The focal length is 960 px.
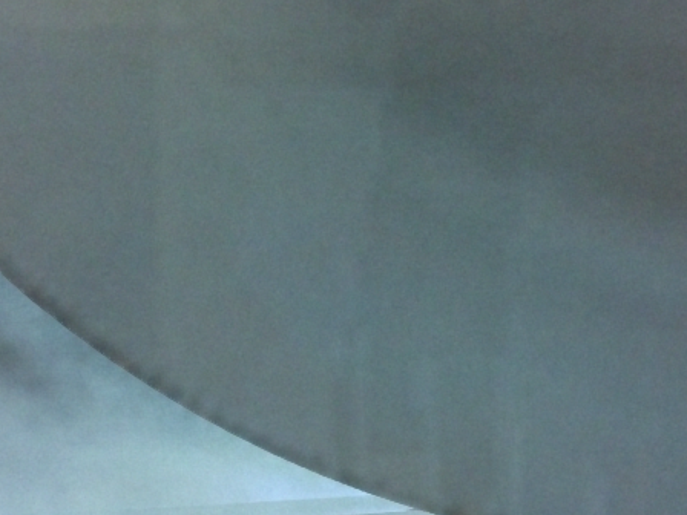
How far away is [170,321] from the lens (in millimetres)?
65

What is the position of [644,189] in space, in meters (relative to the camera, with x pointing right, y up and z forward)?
(0.019, 0.004, 0.062)

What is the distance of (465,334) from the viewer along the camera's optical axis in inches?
2.60

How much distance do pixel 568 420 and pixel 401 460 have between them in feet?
0.040

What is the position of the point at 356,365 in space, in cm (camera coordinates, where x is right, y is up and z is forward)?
(0.1, -0.7, 6.7)

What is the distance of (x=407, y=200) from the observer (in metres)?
0.062

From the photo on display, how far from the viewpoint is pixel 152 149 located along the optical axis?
0.197ft

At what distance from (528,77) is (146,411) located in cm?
4.6

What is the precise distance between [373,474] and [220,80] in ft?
0.101

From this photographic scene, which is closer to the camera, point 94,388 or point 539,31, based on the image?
point 539,31

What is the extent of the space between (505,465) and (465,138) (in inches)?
0.99

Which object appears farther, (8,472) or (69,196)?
(8,472)

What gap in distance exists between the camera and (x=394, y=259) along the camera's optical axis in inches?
2.50

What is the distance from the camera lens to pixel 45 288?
64 millimetres

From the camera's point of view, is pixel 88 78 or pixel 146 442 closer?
pixel 88 78

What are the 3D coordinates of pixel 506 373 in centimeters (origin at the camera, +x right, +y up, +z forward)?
(1.1, -0.8, 6.7)

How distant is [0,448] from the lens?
0.285ft

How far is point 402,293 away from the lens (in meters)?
0.065

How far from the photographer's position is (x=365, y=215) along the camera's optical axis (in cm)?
6.2
